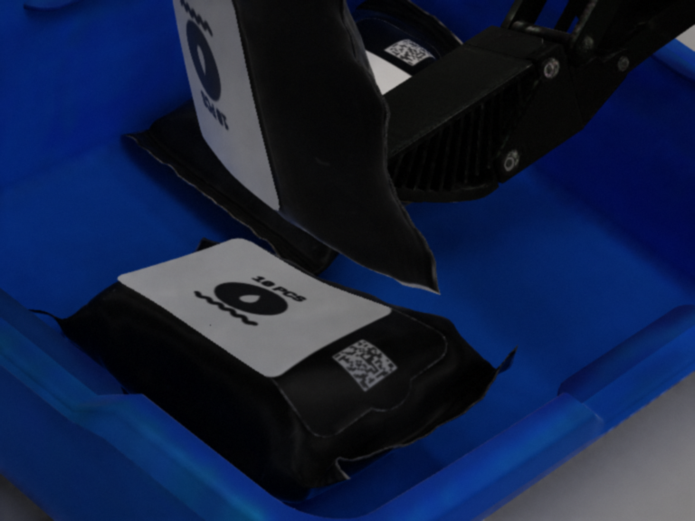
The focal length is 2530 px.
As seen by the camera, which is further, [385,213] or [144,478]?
[144,478]

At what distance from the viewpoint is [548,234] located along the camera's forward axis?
2.909 ft

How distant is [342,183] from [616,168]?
0.362 meters

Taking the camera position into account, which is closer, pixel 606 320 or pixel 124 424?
pixel 124 424

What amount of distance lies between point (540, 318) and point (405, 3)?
14.4 centimetres

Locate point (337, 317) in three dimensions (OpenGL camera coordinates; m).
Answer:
(-0.003, -0.017, -0.752)

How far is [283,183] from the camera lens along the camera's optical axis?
21.84 inches

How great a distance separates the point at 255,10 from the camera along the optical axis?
531 millimetres

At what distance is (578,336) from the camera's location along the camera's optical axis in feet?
2.778

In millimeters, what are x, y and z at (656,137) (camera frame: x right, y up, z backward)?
(107, 43, -880)

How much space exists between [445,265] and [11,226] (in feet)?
0.489

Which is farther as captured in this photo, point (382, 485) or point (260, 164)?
point (382, 485)

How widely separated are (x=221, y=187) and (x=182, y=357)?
0.382 ft

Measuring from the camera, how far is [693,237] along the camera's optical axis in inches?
34.68

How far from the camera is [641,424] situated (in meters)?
0.824

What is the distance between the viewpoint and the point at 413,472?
0.771 metres

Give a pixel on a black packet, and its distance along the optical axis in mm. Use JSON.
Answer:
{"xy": [290, 108], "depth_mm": 540}

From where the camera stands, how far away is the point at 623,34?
0.631 m
